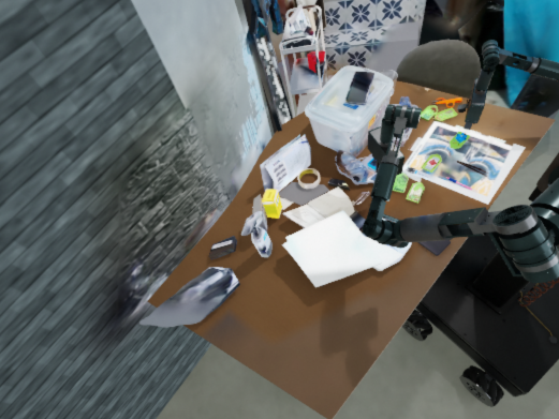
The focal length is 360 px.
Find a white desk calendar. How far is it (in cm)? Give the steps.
Pixel: (293, 156)
Edge pixels: (263, 184), (308, 144)
Size in pixels = √((308 − 263)² + (184 − 144)²) = 60 px
Actual size ≈ 24.8 cm
Depth = focal length × actual size / size in pixels = 360 × 24.8 / 60 = 148.8 cm
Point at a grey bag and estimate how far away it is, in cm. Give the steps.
Pixel: (218, 279)
Edge pixels: (163, 326), (232, 271)
Size in pixels = √((232 − 163)² + (326 − 271)²) = 88 px
Actual size ≈ 30.7 cm
Depth = focal length × actual size / size in pixels = 360 × 30.7 / 88 = 125.6 cm
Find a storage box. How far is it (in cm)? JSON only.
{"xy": [332, 95], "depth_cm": 148.9}
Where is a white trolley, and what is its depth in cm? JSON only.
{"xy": [298, 83], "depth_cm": 197.4}
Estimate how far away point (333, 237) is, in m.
1.296
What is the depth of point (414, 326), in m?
1.683
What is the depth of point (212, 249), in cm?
140.2
